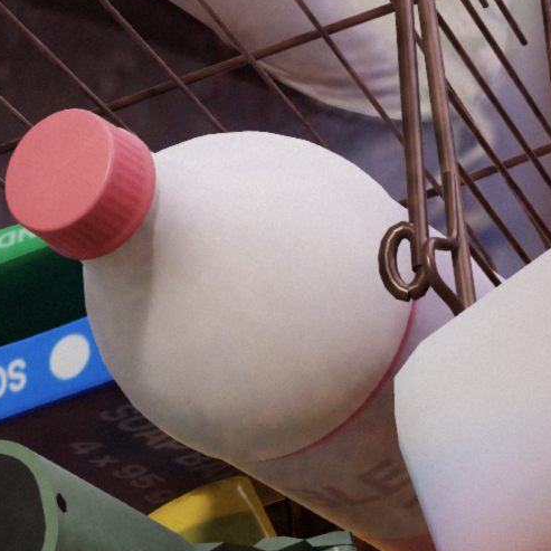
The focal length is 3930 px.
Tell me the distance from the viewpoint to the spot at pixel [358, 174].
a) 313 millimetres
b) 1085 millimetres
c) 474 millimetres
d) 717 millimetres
b) 1085 millimetres
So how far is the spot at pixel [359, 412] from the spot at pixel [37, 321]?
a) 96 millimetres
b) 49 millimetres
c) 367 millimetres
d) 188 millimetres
d) 188 millimetres
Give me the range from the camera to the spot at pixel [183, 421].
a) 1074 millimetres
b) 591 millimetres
a) 1074 millimetres
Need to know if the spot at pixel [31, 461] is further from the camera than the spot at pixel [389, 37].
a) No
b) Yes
a) No
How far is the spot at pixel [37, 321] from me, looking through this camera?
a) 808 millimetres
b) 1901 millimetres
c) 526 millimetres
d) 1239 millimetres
d) 1239 millimetres
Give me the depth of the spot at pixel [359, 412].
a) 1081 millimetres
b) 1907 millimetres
a) 1081 millimetres
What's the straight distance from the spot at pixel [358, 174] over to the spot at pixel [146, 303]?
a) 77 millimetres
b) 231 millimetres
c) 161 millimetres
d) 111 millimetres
a) 77 millimetres
